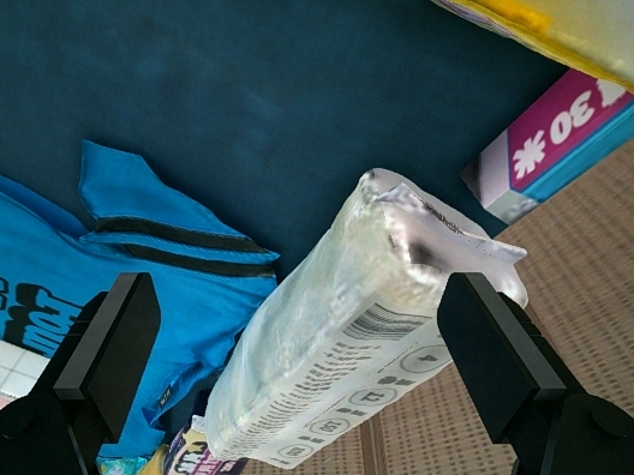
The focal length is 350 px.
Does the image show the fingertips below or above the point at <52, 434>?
Above
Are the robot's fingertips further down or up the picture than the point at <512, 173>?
Down
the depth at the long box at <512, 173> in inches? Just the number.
6.9
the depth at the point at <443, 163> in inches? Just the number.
8.3
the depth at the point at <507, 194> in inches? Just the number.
6.9
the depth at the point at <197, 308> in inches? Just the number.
11.9
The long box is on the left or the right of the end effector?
right
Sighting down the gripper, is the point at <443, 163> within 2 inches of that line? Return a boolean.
False
